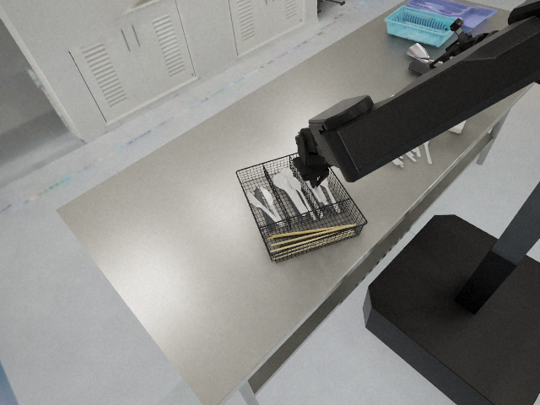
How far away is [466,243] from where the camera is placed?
1505mm

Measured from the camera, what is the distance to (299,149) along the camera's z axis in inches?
35.45

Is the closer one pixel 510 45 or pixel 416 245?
pixel 510 45

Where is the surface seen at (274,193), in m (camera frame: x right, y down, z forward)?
(0.013, -0.025, 1.035)

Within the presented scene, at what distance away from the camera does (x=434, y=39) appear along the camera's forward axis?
1.482 meters

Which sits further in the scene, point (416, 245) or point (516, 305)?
point (416, 245)

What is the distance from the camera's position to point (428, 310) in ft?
4.384

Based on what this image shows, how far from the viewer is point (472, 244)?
150.0 cm

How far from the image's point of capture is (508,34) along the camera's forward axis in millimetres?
509

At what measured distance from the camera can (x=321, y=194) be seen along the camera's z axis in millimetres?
1023

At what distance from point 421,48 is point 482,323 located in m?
1.090

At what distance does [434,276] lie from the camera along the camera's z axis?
142.2cm

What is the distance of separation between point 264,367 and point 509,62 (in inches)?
45.92

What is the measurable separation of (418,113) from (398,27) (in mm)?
1261

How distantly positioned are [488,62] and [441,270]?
1.113 metres

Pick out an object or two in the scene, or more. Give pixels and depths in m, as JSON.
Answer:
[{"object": "blue plastic basket", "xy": [435, 30], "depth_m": 1.584}]

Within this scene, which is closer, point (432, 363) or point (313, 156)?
point (313, 156)

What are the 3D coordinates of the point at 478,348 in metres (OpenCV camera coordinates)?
(0.719, 0.501, 1.239)
